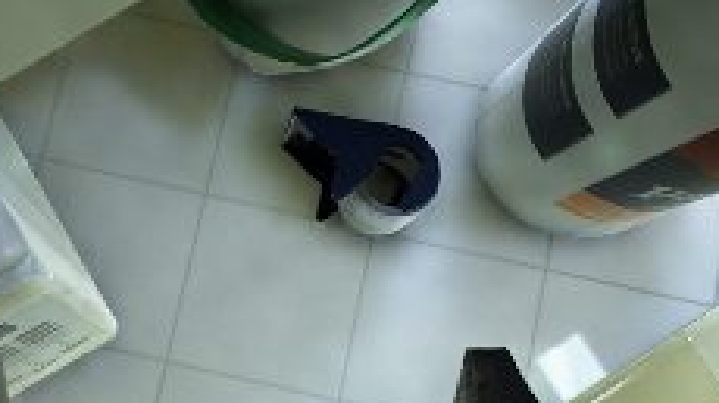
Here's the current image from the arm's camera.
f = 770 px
What distance is the spot at column 148, row 288 from the camera at in inches? 18.1 in
The spot at column 442, row 260 is how far from the camera in inches? 19.8 in
depth of the spot at column 348, row 29
Give it in inches. 18.2 in
How far apart, point to point, are the spot at column 348, row 29 and the spot at column 364, row 235 in inches? 4.9 in
